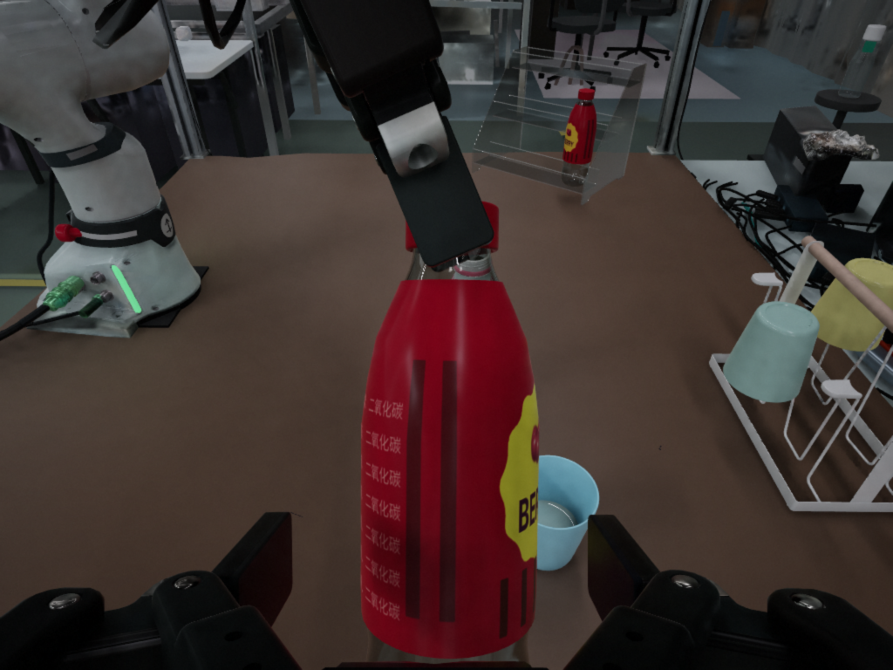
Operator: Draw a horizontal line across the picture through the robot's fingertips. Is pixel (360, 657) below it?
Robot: yes
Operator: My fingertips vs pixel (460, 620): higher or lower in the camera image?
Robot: higher
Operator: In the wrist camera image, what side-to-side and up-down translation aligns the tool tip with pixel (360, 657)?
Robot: left by 0.067 m, down by 0.217 m
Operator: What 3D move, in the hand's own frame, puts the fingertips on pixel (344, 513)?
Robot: left by 0.101 m, down by 0.140 m, forward by 0.387 m
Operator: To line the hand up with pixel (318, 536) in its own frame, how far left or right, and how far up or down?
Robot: left by 0.121 m, down by 0.154 m
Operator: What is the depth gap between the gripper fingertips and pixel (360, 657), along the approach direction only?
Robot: 0.277 m
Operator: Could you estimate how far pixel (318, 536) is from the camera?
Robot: 0.532 m
